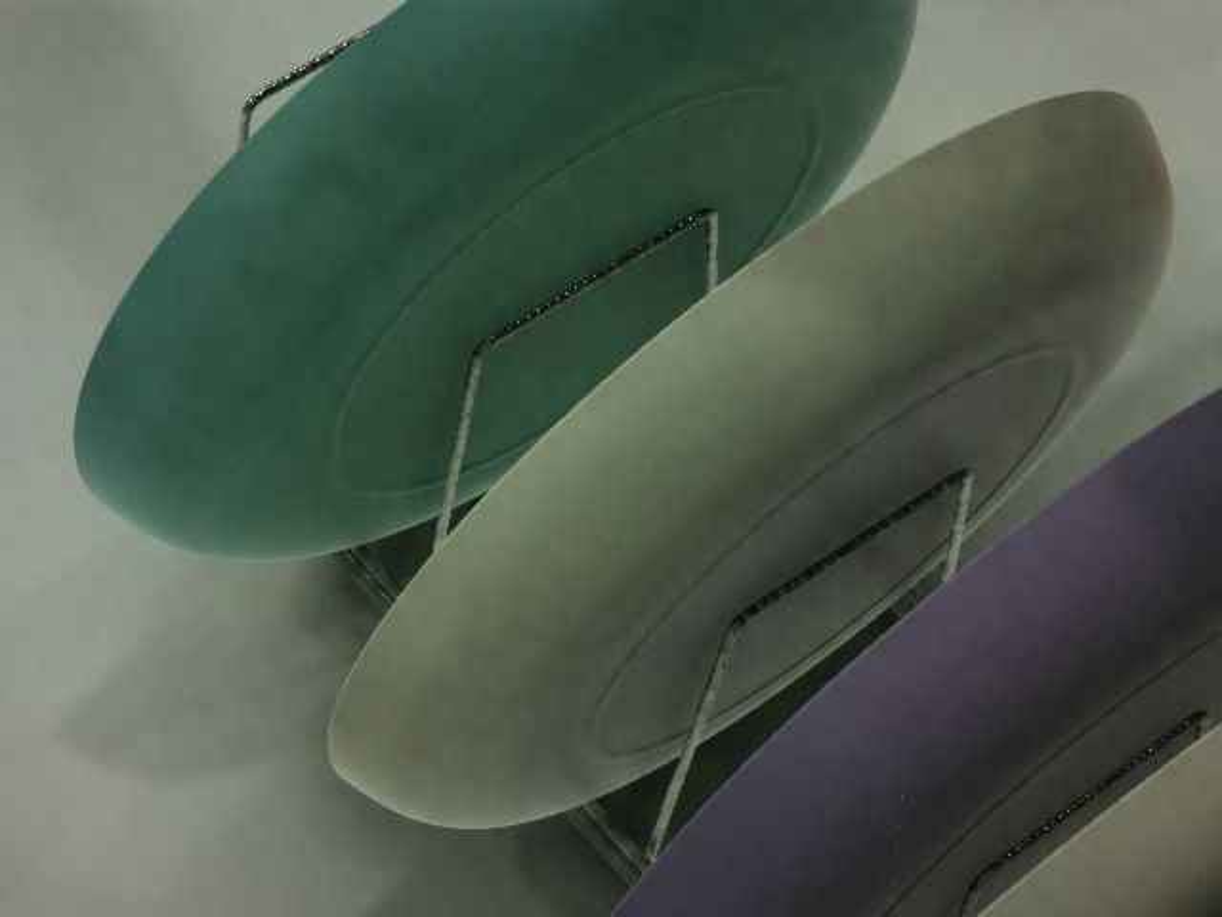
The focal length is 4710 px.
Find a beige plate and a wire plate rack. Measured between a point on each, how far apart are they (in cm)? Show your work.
Beige plate: pixel (1026, 205), depth ≈ 83.6 cm
Wire plate rack: pixel (592, 814), depth ≈ 96.7 cm
Offset in the image plane ≈ 14.1 cm
Depth offset = 96.7 − 83.6 = 13.1 cm
Total distance = √(offset in the image plane² + depth offset²) = √(14.1² + 13.1²) = 19.2 cm
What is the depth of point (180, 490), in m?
0.897
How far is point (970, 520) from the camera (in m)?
0.950
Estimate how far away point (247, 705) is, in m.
0.990
